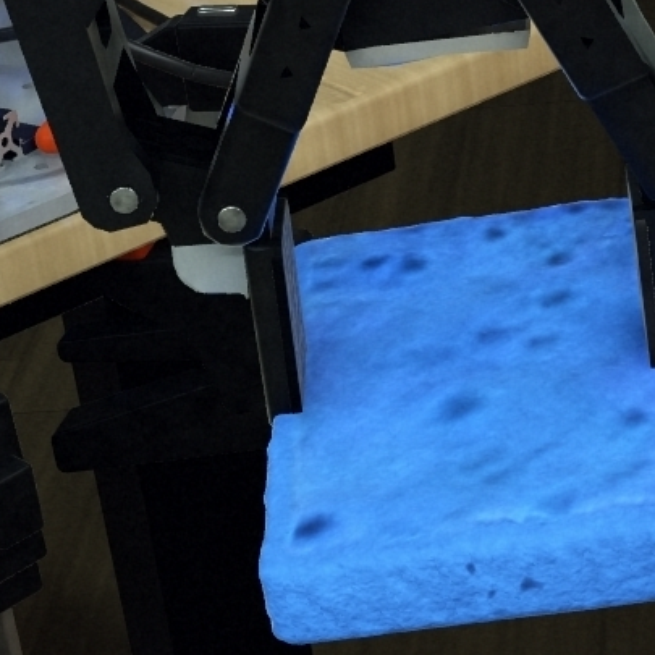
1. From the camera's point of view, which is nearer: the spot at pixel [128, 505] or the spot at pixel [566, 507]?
spot at pixel [566, 507]
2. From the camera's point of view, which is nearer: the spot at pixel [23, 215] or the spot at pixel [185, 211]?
spot at pixel [185, 211]
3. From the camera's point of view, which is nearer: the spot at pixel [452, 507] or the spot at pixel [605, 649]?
spot at pixel [452, 507]
